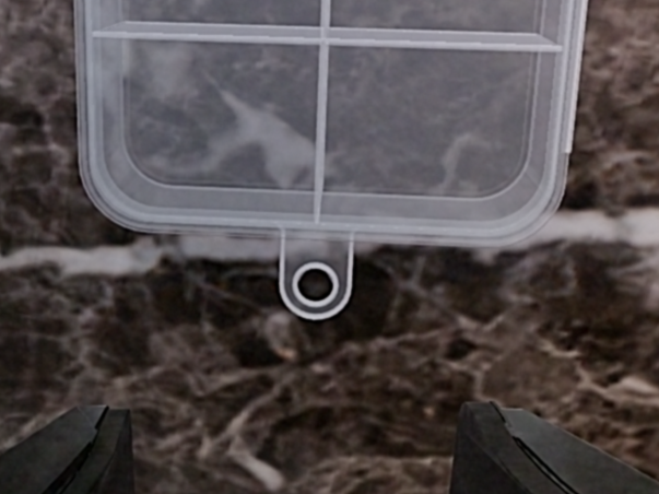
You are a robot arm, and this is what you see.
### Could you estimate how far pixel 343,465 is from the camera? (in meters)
0.181 metres

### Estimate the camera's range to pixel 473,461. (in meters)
0.083 metres

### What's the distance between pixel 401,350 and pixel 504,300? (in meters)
0.018 metres

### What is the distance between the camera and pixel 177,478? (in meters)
0.183 metres

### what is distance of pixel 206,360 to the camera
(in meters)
0.176 metres

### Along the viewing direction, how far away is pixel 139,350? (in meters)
0.176 metres

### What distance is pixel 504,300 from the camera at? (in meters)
0.172 metres

